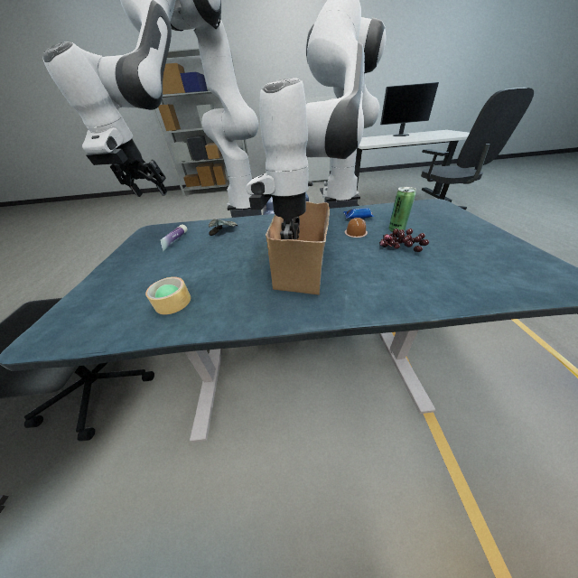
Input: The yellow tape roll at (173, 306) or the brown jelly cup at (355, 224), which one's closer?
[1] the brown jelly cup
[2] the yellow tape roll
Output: [2]
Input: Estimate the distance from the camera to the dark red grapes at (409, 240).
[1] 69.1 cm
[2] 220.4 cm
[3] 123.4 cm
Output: [1]
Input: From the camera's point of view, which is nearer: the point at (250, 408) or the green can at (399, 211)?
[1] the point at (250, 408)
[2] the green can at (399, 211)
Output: [2]
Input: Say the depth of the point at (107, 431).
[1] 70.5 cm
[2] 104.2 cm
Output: [2]
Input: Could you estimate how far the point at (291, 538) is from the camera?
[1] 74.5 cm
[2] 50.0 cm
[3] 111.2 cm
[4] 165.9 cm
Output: [1]
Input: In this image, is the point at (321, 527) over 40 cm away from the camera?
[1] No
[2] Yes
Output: [2]
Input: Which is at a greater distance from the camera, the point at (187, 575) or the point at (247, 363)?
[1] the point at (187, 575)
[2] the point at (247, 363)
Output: [2]
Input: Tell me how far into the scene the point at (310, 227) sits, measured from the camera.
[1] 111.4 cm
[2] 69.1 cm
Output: [2]
